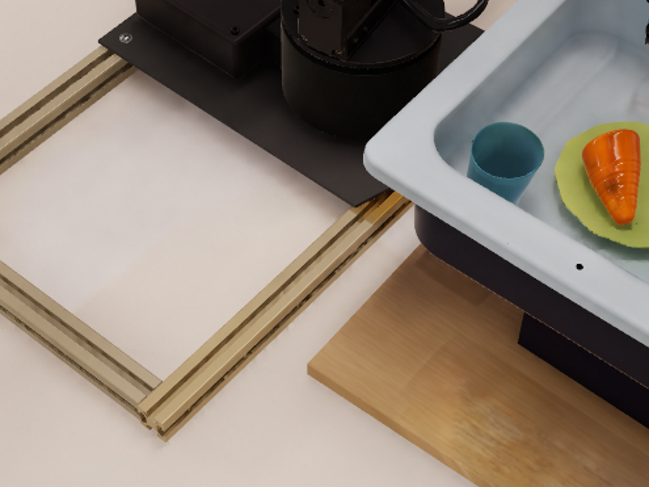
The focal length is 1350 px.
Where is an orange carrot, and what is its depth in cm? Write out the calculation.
Location: (614, 175)
Opposite edges: (611, 131), (611, 216)
Apparent span = 216 - 131 = 85 px
Real span ≈ 4.5 cm
Distance = focal length * real span / apparent span = 1350 * 4.5 / 85 = 71.5 cm
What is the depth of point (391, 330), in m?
0.788
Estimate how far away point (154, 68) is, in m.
0.882
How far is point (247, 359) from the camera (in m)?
0.777
